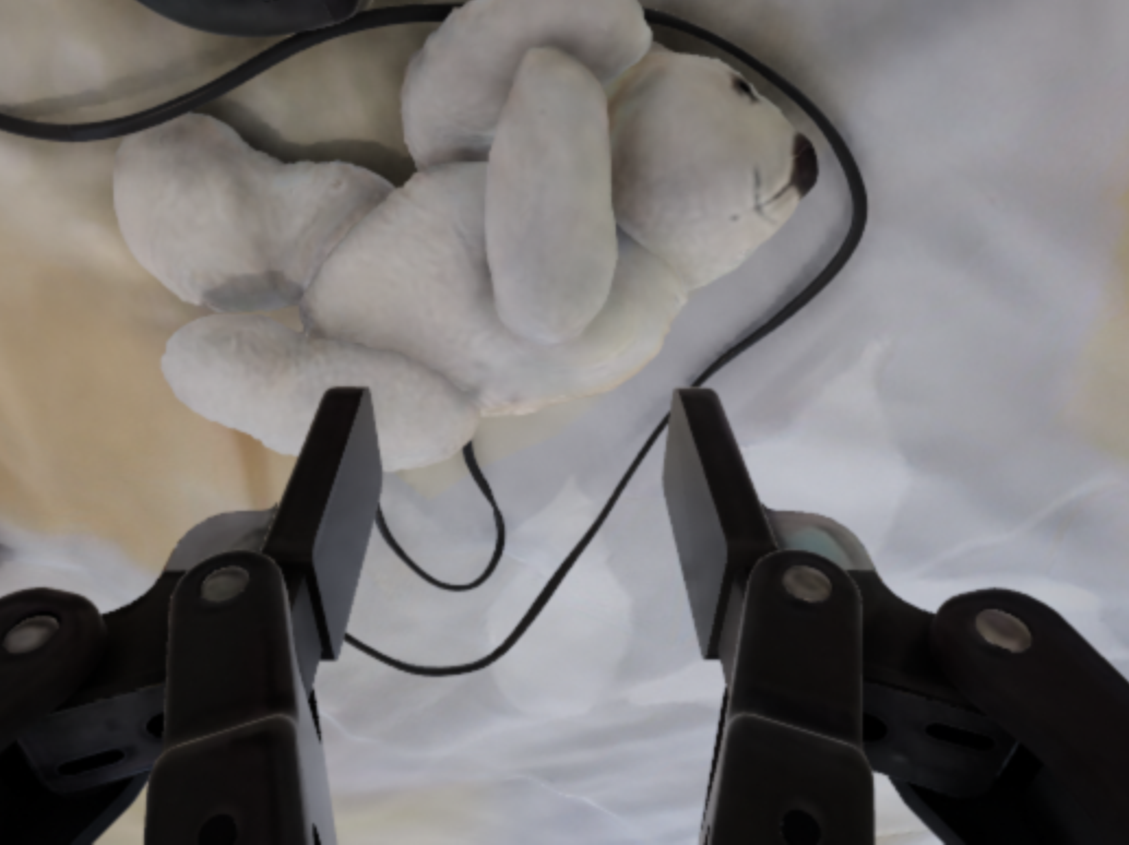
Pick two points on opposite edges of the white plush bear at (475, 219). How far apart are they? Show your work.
Actual size ≈ 16.9 cm
Endpoints: (166, 346), (767, 100)
Size in the image = √((767 - 166)² + (346 - 100)²) = 649 px
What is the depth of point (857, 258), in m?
0.28
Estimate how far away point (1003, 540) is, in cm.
39.2
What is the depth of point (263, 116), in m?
0.23
